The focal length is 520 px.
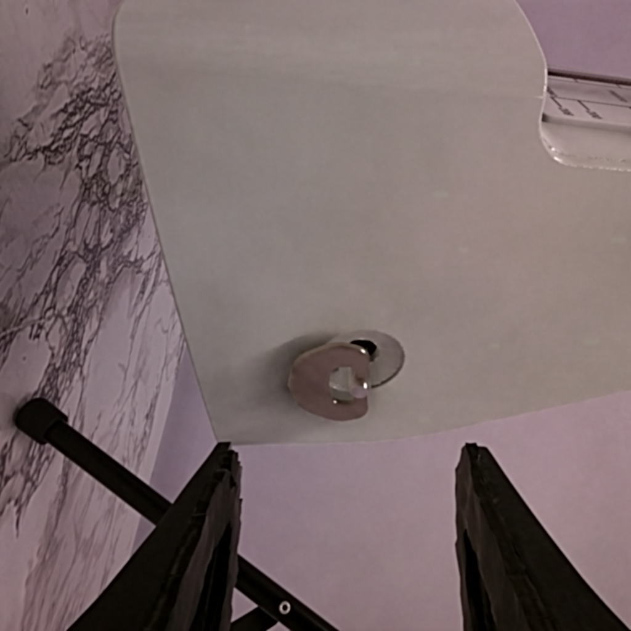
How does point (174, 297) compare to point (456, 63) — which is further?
point (174, 297)

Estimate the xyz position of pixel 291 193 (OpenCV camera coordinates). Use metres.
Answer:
(-0.004, -0.020, 0.085)

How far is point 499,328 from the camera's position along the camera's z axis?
0.354 feet

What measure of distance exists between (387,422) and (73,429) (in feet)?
0.641

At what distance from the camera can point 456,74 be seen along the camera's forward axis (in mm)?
76

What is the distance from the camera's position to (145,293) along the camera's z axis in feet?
1.486

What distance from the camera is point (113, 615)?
6.1cm

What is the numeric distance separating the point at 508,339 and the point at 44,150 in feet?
0.792

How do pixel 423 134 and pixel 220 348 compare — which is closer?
pixel 423 134

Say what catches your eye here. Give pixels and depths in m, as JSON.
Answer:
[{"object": "black music stand", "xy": [137, 494], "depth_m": 0.248}]

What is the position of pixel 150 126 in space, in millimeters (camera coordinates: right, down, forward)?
(-25, -28, 78)

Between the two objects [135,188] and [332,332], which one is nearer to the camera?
[332,332]

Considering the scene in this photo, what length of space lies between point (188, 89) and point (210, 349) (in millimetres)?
51

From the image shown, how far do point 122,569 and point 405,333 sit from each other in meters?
0.066

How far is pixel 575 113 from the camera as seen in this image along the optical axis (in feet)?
0.330

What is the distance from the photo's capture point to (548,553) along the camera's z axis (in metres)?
0.068

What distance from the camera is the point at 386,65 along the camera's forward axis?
0.075 m

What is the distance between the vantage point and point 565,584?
2.49 inches
